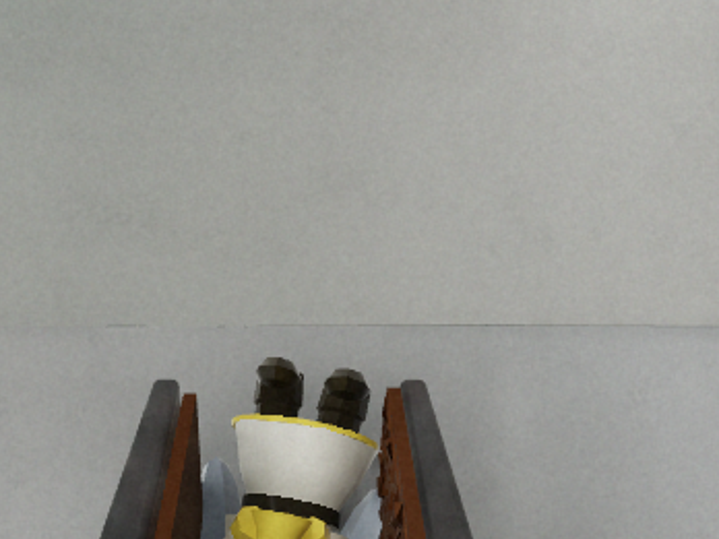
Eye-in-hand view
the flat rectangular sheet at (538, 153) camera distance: 8.5 in
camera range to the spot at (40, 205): 7.7 in
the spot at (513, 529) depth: 7.3 in
